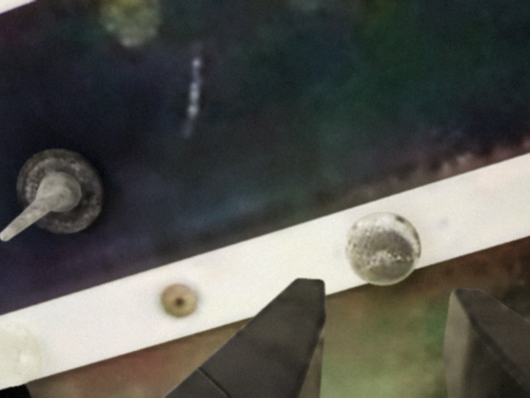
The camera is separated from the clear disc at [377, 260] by 15.7 cm.
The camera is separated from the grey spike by 15.8 cm.
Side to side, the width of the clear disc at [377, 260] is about 1.6 cm.
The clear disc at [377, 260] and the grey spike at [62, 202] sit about 6.4 cm from each other.
